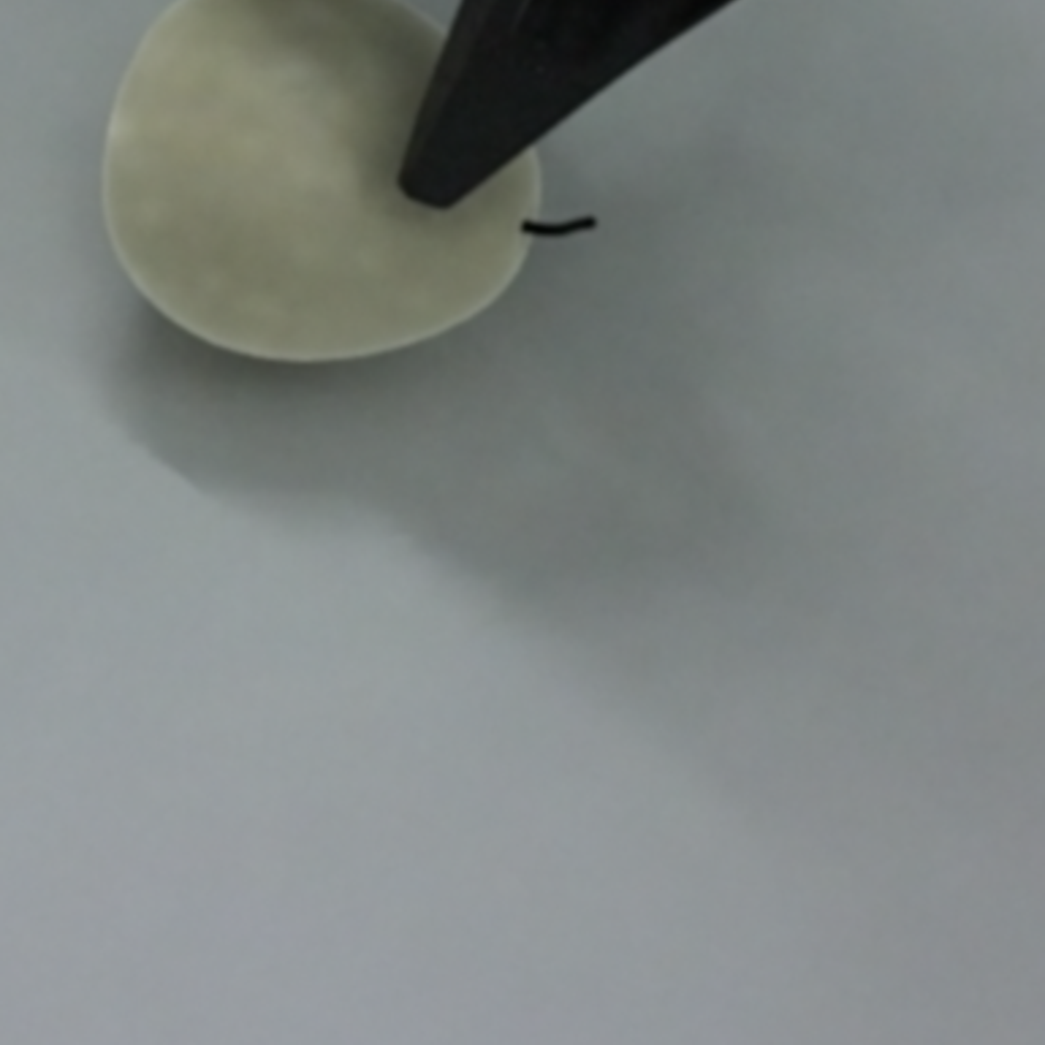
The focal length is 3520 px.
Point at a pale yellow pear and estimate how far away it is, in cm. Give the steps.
Pixel: (215, 156)
Opposite edges: (171, 7), (431, 334)
Apparent size = √((431 − 171)² + (334 − 7)²) = 418 px
True size ≈ 7.9 cm
Depth = focal length × true size ÷ apparent size = 3520 × 7.9 ÷ 418 = 66.5 cm
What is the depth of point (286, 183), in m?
0.644
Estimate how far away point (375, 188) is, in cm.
64.5
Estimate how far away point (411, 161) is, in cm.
63.5
